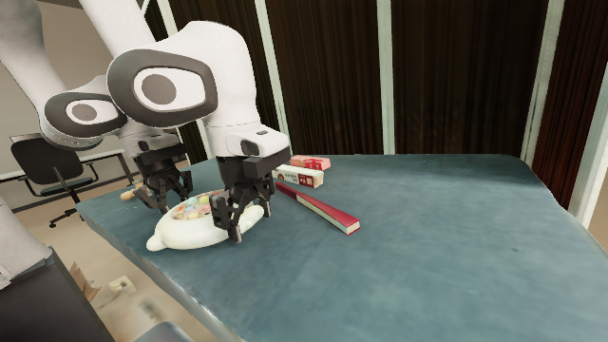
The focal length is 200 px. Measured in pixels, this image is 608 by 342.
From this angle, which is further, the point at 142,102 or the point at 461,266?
the point at 461,266

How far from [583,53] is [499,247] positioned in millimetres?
532

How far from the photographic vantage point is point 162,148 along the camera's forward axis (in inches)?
18.02

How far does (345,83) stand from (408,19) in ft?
1.166

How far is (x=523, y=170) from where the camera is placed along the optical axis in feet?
1.592

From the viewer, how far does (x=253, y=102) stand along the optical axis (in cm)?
31.6

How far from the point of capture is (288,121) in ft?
4.247

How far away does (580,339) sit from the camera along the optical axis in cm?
18.0

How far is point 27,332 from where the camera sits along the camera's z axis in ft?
1.397

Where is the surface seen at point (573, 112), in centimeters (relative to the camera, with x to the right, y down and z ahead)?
(62.1, -13.5, 47.0)

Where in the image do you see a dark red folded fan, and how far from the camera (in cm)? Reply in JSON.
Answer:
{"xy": [338, 220], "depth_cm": 38.2}

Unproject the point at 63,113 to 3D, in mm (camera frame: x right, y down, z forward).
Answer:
(-429, -102, 363)

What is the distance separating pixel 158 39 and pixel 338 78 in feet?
4.140

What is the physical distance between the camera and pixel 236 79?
0.917 feet

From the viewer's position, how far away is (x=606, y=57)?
13.46 inches

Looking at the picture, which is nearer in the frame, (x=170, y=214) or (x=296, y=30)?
(x=170, y=214)

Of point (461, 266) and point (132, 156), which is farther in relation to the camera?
point (132, 156)

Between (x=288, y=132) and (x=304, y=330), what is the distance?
117.3 centimetres
